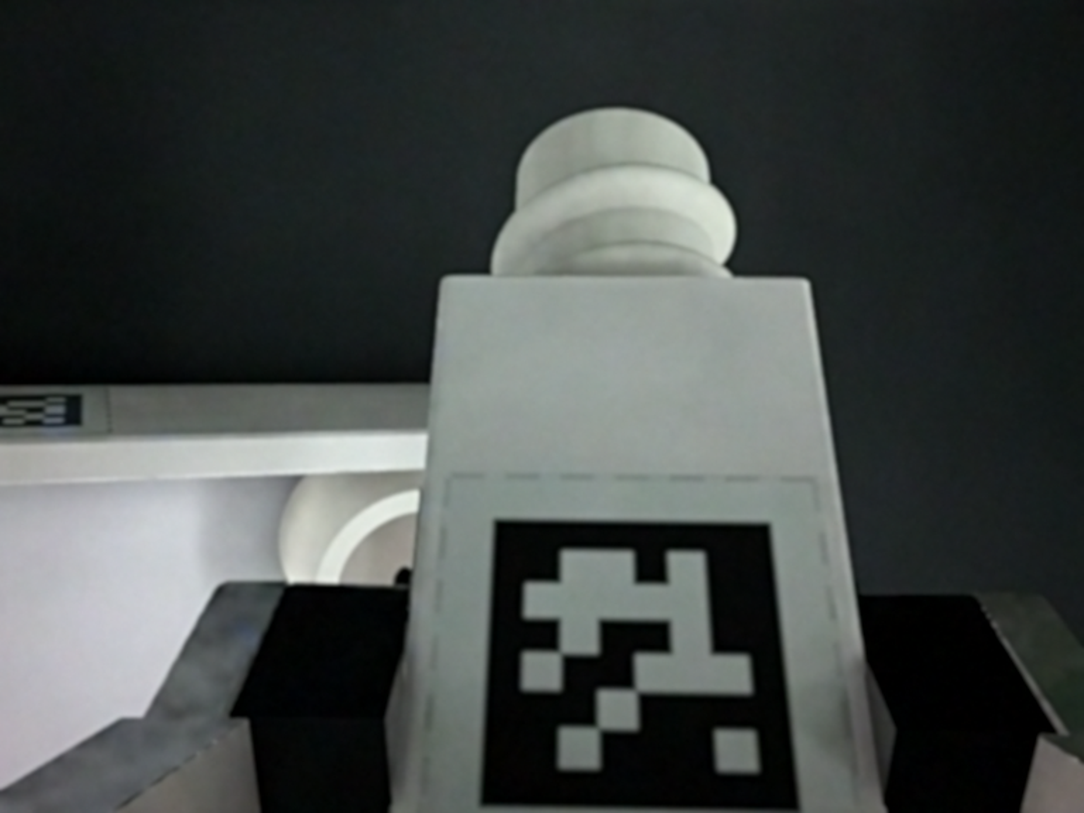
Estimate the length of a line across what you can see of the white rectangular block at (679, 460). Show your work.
Physical size ≈ 3.0 cm
Edges: (425, 460), (834, 460)
Size in the image = 834 - 425 = 409 px
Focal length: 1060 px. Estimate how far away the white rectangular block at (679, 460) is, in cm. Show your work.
Distance from the camera = focal length × physical size / size in the image = 1060 × 3.0 / 409 = 7.8 cm
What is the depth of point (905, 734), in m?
0.062
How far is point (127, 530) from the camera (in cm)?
16.8
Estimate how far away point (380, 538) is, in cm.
18.5
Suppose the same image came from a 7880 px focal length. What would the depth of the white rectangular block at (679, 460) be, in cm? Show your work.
Distance from the camera = focal length × physical size / size in the image = 7880 × 3.0 / 409 = 57.8 cm
